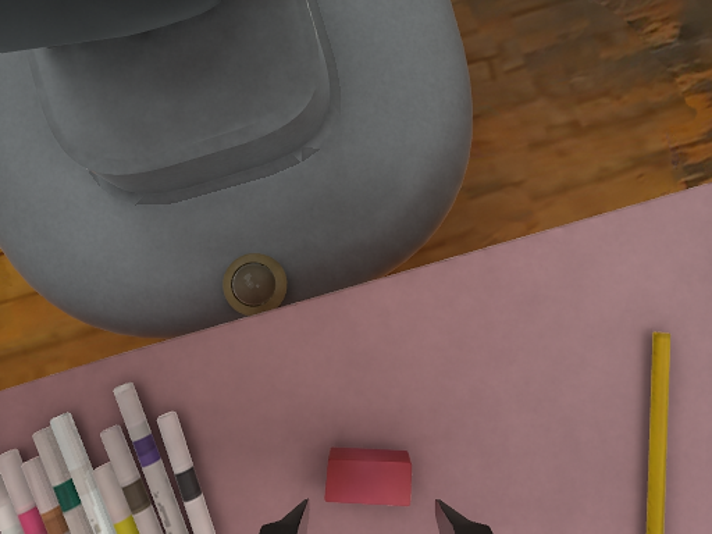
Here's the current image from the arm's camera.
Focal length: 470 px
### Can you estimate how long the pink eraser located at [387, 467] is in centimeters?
3.9 cm

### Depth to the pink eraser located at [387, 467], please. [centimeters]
21.7 cm

